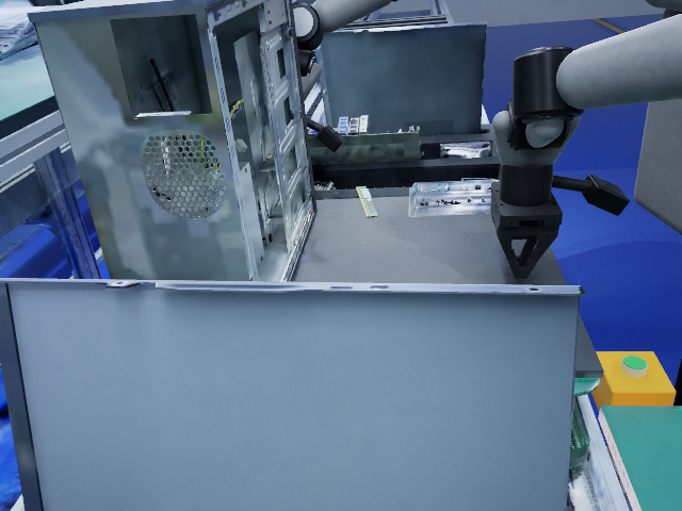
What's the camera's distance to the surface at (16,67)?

about 96.0 cm

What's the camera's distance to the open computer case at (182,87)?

about 81.7 cm

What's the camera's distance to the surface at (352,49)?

about 117.7 cm

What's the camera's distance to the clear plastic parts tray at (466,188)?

about 99.0 cm

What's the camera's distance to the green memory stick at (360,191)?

about 102.5 cm

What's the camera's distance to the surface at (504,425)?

about 31.7 cm

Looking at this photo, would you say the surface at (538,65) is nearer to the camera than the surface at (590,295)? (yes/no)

yes

